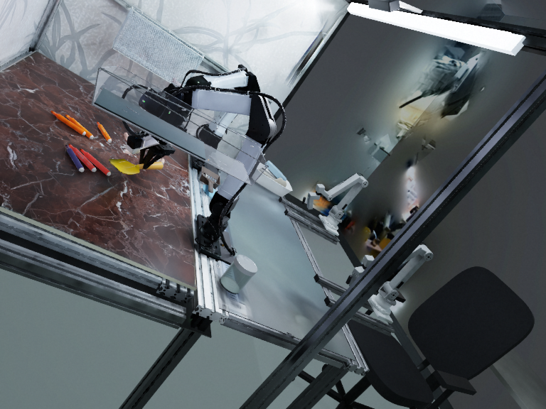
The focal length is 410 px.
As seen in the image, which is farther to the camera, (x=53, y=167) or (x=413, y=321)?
(x=413, y=321)

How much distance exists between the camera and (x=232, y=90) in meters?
1.18

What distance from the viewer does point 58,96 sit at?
1466 millimetres

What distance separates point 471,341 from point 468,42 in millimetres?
1553

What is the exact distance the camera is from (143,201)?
1242 millimetres

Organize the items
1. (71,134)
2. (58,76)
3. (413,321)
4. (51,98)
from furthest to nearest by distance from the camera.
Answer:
1. (413,321)
2. (58,76)
3. (51,98)
4. (71,134)

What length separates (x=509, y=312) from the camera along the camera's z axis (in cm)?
202.4

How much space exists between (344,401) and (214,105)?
1768 mm

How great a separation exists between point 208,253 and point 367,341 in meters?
1.26

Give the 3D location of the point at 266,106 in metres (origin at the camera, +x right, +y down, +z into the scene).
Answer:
(-0.019, -0.272, 1.148)

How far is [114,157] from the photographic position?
4.435 feet

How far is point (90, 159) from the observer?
123.1 centimetres

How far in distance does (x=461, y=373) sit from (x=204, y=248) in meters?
1.57

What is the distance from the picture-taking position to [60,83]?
1.58 m

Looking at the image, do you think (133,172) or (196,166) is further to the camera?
(196,166)

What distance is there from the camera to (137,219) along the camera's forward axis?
1141mm

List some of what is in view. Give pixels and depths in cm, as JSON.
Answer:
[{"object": "white mesh basket", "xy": [168, 77], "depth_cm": 188.0}, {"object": "yellow toy shovel", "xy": [134, 169], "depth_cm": 124.5}, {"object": "clear plastic bin", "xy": [232, 159], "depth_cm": 82.8}, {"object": "white tub", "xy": [266, 182], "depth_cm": 209.4}]

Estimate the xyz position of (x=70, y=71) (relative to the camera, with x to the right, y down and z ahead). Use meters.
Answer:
(-0.857, -0.565, 1.747)
